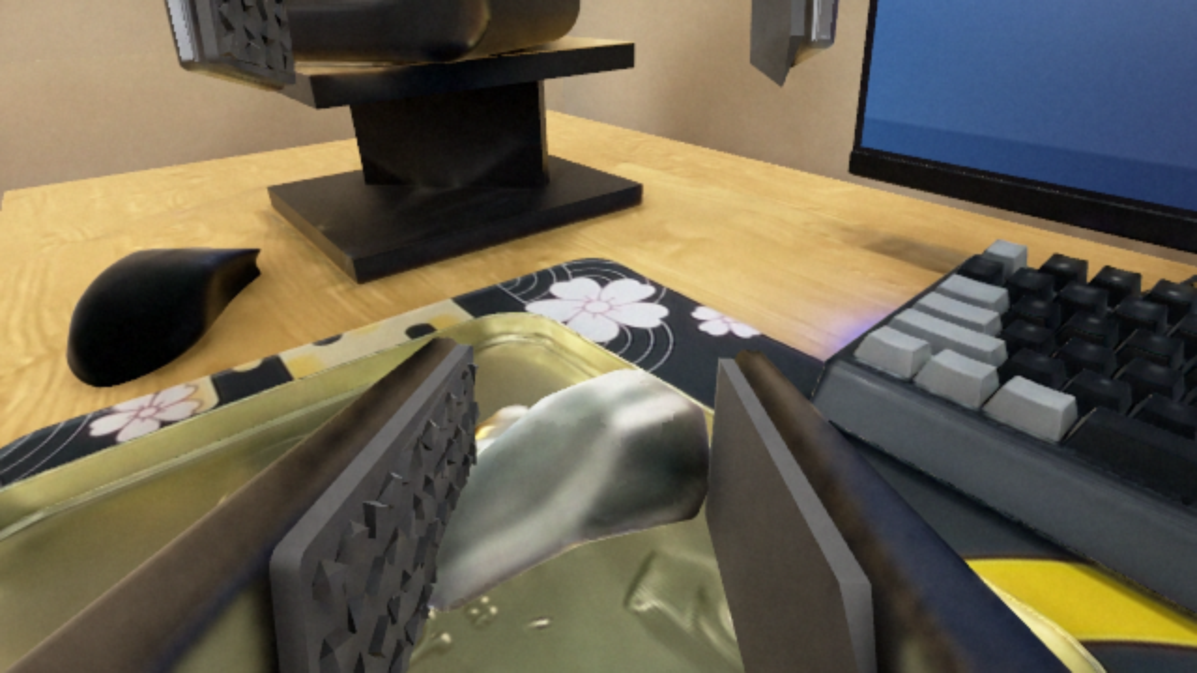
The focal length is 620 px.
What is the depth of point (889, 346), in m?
0.233
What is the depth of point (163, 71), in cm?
59.5
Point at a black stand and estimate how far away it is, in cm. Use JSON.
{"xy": [459, 191], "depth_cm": 46.9}
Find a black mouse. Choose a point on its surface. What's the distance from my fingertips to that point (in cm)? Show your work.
Where the fingertips would meet: pixel (593, 431), depth ≈ 9.0 cm
Black mouse: pixel (120, 341), depth ≈ 27.9 cm
Forward = object depth - fingertip depth = 27.9 - 9.0 = 18.9 cm
Right of the fingertips ≈ -21.3 cm
Down from the fingertips ≈ -1.2 cm
Distance = √(forward² + right² + down²) = √(18.9² + (-21.3)² + (-1.2)²) = 28.5 cm
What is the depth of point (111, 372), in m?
0.275
